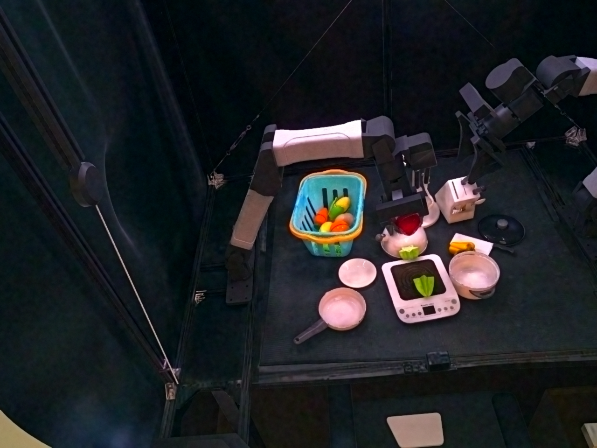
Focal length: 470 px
Q: For this image, determine the depth of the toy frying pan at 336,305.
A) 118.8 centimeters B) 229.3 centimeters C) 61.6 centimeters D) 31.9 centimeters
A: A)
Q: Tell me which of the toy basket at 329,178 and the pale flat trapezoid at 402,426 sits nearer to the lens.
A) the toy basket B) the pale flat trapezoid
A: B)
Q: Estimate the real-world distance between pixel 172,384 and the toy frying pan at 336,305.
A) 93.0 centimeters B) 42.9 centimeters
A: B)
Q: depth from camera for pixel 336,129
A) 46.7 centimeters B) 94.5 centimeters C) 66.5 centimeters D) 32.9 centimeters
A: B)
Q: In the actual world, the toy pot at 475,269 is how far from the pale flat trapezoid at 402,426?
A) 22.0 centimeters B) 11.2 centimeters C) 5.7 centimeters D) 43.3 centimeters
A: D)
Q: Give me the range from the camera to the toy plate at 363,268.
A) 80.6 centimeters B) 51.5 centimeters C) 126.2 centimeters D) 197.6 centimeters
A: C)
Q: ok so pixel 409,87 and pixel 172,384, which one is further away from the camera in this shot
A) pixel 172,384 B) pixel 409,87
A: B)
Q: What's the camera depth reading for the toy pot at 475,269?
A) 120.2 centimeters B) 43.6 centimeters C) 199.7 centimeters D) 72.4 centimeters
A: A)
